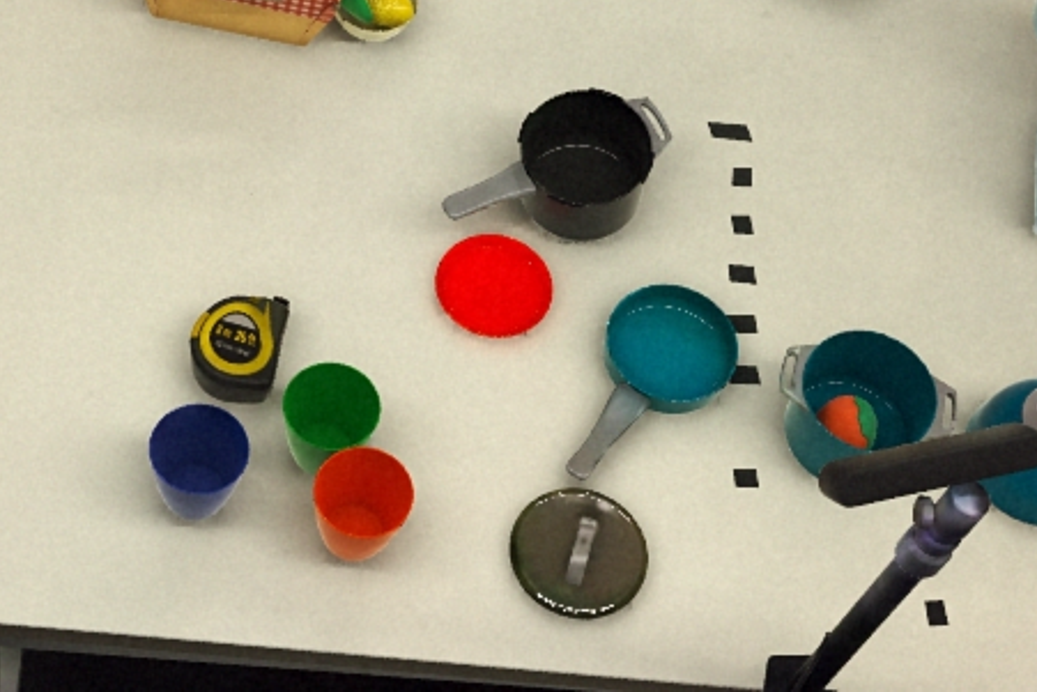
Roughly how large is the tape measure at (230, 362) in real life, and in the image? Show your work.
Actual span ≈ 8.8 cm
Opposite edges: (222, 401), (246, 296)
Apparent span = √((246 - 222)² + (401 - 296)²) = 108 px
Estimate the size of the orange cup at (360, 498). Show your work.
Actual span ≈ 8.2 cm
Opposite edges: (321, 537), (397, 462)
Apparent span = √((397 - 321)² + (537 - 462)²) = 107 px
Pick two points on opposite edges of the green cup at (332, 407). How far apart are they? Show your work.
Actual span ≈ 8.0 cm
Opposite edges: (287, 435), (372, 383)
Apparent span = √((372 - 287)² + (435 - 383)²) = 100 px
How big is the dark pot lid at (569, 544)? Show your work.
Actual span ≈ 11.2 cm
Opposite edges: (529, 503), (627, 602)
Apparent span = √((627 - 529)² + (602 - 503)²) = 139 px
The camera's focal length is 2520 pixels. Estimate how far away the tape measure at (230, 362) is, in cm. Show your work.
Distance = focal length × actual span / apparent span = 2520 × 8.8 / 108 = 205.3 cm
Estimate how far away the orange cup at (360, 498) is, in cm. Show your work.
Distance = focal length × actual span / apparent span = 2520 × 8.2 / 107 = 193.1 cm
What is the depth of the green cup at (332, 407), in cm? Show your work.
Distance = focal length × actual span / apparent span = 2520 × 8.0 / 100 = 201.6 cm
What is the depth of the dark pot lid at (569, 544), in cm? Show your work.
Distance = focal length × actual span / apparent span = 2520 × 11.2 / 139 = 203.1 cm
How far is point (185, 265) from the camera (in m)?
2.120
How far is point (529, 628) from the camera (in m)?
1.985
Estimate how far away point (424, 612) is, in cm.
198.0
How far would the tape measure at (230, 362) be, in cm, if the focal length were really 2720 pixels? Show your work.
Distance = focal length × actual span / apparent span = 2720 × 8.8 / 108 = 221.6 cm
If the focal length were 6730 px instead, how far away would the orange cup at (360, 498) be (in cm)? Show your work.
Distance = focal length × actual span / apparent span = 6730 × 8.2 / 107 = 515.8 cm
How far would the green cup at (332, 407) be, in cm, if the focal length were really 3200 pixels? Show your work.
Distance = focal length × actual span / apparent span = 3200 × 8.0 / 100 = 256.0 cm
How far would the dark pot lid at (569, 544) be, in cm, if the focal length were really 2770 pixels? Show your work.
Distance = focal length × actual span / apparent span = 2770 × 11.2 / 139 = 223.2 cm
